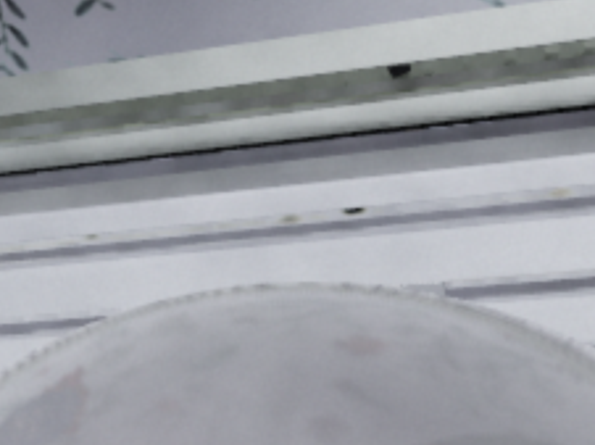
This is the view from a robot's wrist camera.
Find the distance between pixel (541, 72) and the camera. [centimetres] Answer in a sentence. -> From the viewpoint of this photo, pixel (541, 72) is 23.9 cm away.
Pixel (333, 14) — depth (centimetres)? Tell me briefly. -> From the lens, pixel (333, 14) is about 20.2 cm away.
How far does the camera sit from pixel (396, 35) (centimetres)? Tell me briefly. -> The depth at pixel (396, 35) is 22.8 cm.
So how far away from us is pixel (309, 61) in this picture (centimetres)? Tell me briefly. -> Pixel (309, 61) sits 23.5 cm from the camera.
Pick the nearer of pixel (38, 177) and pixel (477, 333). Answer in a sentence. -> Of the two, pixel (38, 177) and pixel (477, 333), the one nearest the camera is pixel (477, 333).
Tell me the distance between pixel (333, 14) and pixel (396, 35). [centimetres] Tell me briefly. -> The straight-line distance between pixel (333, 14) and pixel (396, 35) is 3.0 cm.
